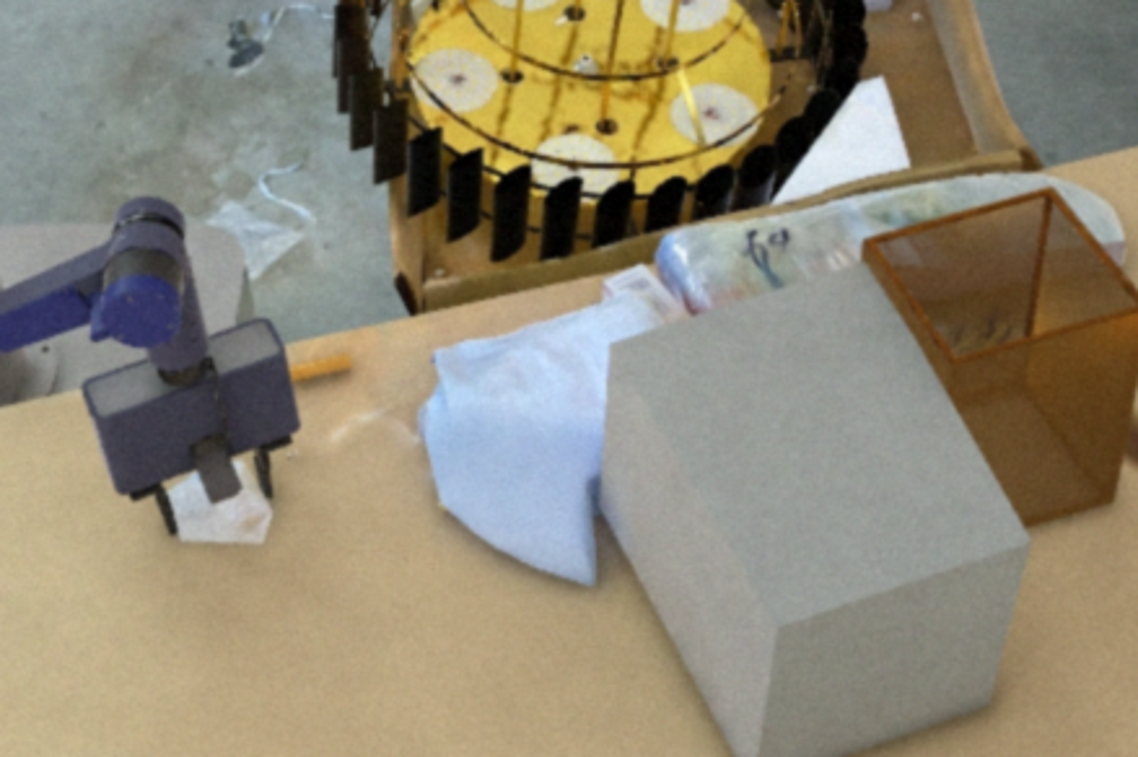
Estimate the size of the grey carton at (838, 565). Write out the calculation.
True span ≈ 31.9 cm
Edge pixels: (701, 313), (927, 728)
Apparent span = √((927 - 701)² + (728 - 313)²) = 473 px
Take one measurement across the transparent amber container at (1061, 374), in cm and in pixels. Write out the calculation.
True span ≈ 21.8 cm
Edge pixels: (962, 210), (1119, 468)
Apparent span = √((1119 - 962)² + (468 - 210)²) = 302 px
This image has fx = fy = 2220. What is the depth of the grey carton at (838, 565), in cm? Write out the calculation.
Distance = focal length · true span / apparent span = 2220 · 31.9 / 473 = 149.7 cm
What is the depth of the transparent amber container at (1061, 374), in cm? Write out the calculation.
Distance = focal length · true span / apparent span = 2220 · 21.8 / 302 = 160.3 cm
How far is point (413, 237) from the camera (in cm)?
210.2
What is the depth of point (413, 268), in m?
2.067
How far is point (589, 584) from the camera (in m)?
1.637
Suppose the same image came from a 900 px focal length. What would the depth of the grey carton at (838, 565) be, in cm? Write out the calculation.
Distance = focal length · true span / apparent span = 900 · 31.9 / 473 = 60.7 cm
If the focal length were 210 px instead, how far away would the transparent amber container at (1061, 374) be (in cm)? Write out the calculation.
Distance = focal length · true span / apparent span = 210 · 21.8 / 302 = 15.2 cm
